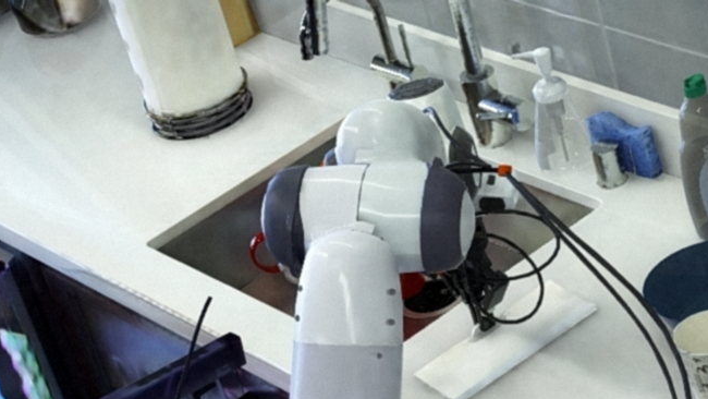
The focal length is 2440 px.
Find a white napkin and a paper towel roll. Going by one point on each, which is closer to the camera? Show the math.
White napkin: pixel (470, 372), depth ≈ 305.0 cm
Paper towel roll: pixel (188, 76), depth ≈ 373.1 cm
Depths: 305.0 < 373.1
Answer: white napkin
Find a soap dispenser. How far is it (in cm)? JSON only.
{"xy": [557, 123], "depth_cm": 336.1}
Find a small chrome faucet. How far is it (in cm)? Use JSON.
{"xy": [381, 61], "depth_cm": 366.0}
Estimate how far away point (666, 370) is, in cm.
232.9
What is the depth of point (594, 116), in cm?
337.1
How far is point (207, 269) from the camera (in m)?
3.642
